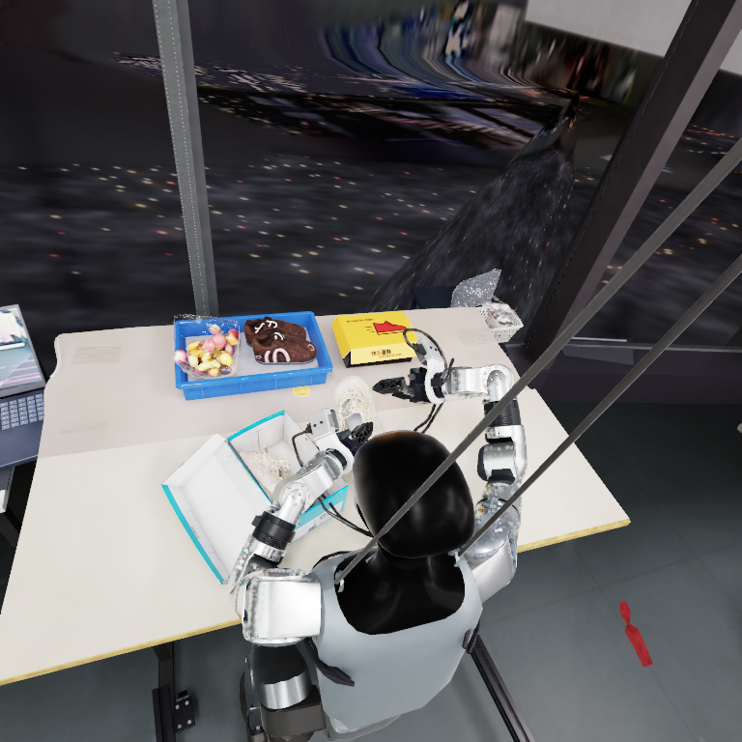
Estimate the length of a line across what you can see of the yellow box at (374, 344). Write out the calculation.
Real size ≈ 15.6 cm
Endpoints: (371, 313), (376, 365)
Apparent size = √((376 - 371)² + (365 - 313)²) = 52 px
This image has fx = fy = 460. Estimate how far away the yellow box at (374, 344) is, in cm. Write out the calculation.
Depth = focal length × real size / apparent size = 460 × 15.6 / 52 = 138.0 cm
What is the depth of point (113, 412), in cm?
105.2
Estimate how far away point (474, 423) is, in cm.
118.5
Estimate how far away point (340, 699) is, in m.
0.58
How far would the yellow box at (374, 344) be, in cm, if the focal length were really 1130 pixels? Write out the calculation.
Depth = focal length × real size / apparent size = 1130 × 15.6 / 52 = 339.0 cm
